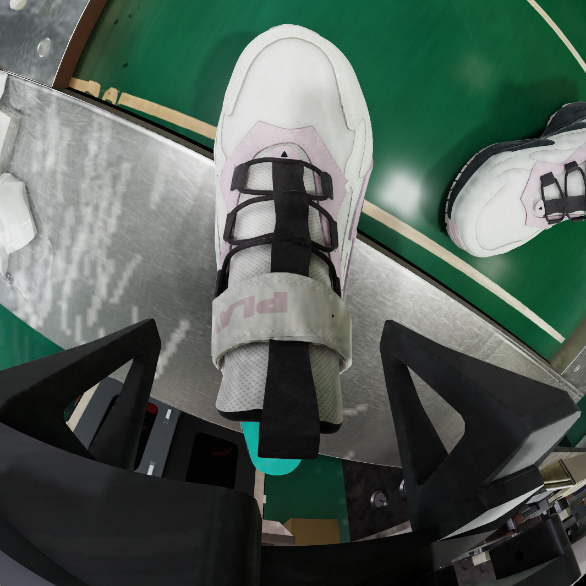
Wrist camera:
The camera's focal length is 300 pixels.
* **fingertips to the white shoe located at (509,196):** Right: 183 mm, up: 42 mm and forward: 99 mm.
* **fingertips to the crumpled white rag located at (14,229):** Left: 265 mm, up: 14 mm and forward: 114 mm.
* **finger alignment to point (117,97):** Left: 146 mm and up: 119 mm.
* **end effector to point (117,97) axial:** 167 mm.
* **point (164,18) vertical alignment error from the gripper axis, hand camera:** Up: 187 mm.
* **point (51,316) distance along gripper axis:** 134 mm.
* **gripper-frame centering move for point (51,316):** Left: 278 mm and down: 105 mm.
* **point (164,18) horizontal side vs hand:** Left.
